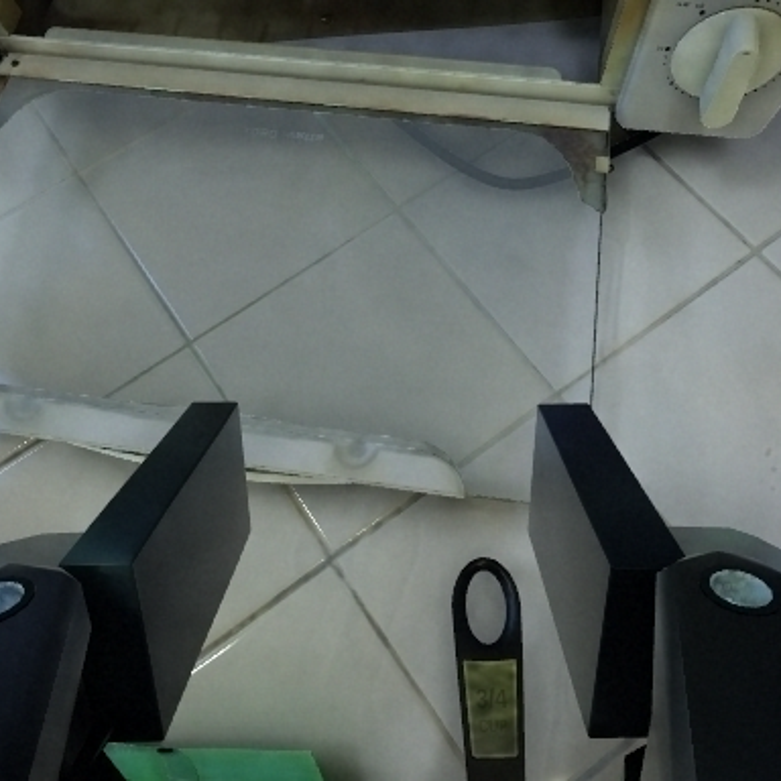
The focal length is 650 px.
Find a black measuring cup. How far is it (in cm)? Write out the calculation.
Position in the image: (489, 755)
Endpoints: (457, 672), (522, 667)
Span in pixels = sqrt((522 - 457)**2 + (672 - 667)**2) = 65 px
Real span ~ 2.0 cm
Distance from the camera = focal length * real span / span in pixels = 650 * 2.0 / 65 = 20.0 cm
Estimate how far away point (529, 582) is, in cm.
24.3
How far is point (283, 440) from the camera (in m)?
0.23
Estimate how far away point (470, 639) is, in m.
0.20
